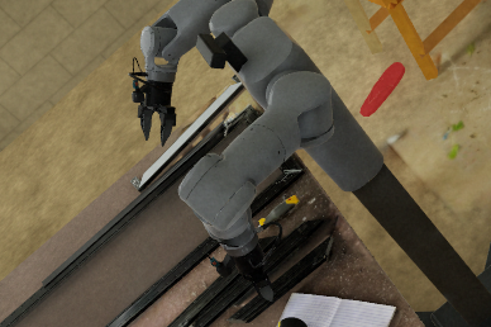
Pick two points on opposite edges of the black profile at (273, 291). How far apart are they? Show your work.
Real span ≈ 28.1 cm
Edges: (236, 323), (331, 245)
Apparent span = √((331 - 236)² + (323 - 245)²) = 123 px
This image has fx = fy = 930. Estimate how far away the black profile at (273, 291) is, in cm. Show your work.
Distance = focal length · real span / apparent span = 930 · 28.1 / 123 = 212.5 cm
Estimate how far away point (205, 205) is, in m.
1.581
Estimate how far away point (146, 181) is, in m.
2.657
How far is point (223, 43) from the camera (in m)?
1.859
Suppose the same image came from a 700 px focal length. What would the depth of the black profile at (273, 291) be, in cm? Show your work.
Distance = focal length · real span / apparent span = 700 · 28.1 / 123 = 159.9 cm
